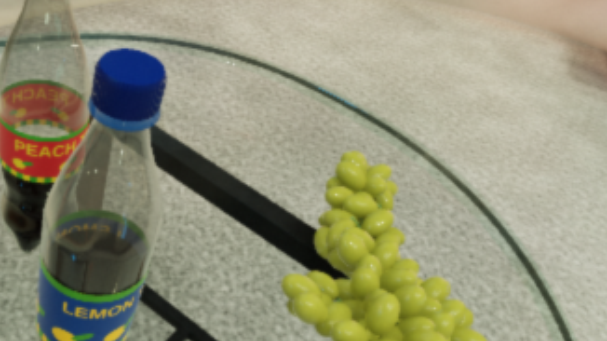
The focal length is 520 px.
**Question:** Checking: how far is the point at (x=512, y=140) from my camera right now, in m? Tell me briefly.
**Answer:** Depth: 1.72 m.

**Question:** At what distance from the camera does the point at (x=341, y=176) appear, in m? Tell me briefly.
**Answer:** Approximately 0.53 m.

**Question:** Give the depth of the clear bottle at (x=121, y=213) relative to the camera. [m] Tell me briefly.
**Answer:** About 0.22 m from the camera.

**Question:** Which lies at a shorter distance from the camera: the point at (x=604, y=282) or the point at (x=107, y=295)? Answer in a sentence.
**Answer:** The point at (x=107, y=295) is nearer the lens.

**Question:** Less than 0.8 m between the lens and the point at (x=153, y=28)?
**Answer:** No

**Question:** How far away does the point at (x=293, y=28) sit from the point where this was shot, in m? Answer in a sentence.
**Answer:** I'd estimate 1.82 m.

**Question:** What's the distance to the point at (x=445, y=153) from the camera position, in m? Answer in a sentence.
**Answer:** It's 1.54 m away.

